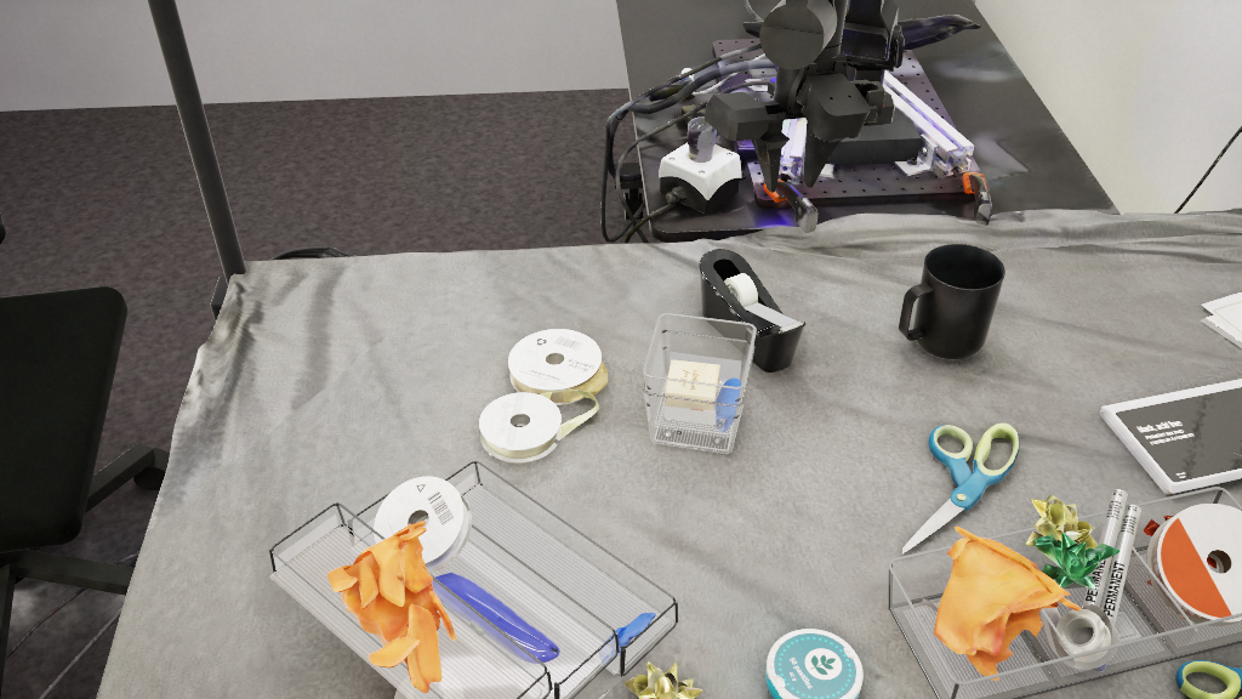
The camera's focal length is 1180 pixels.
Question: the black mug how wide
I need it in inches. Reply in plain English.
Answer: The width across the black mug works out to 3.7 inches.

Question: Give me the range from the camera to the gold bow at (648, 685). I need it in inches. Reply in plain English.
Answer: The distance from the camera to the gold bow at (648, 685) is 37.4 inches.

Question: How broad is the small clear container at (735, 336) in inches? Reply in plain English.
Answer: A gripper closing on the small clear container at (735, 336) needs an opening of about 4.2 inches.

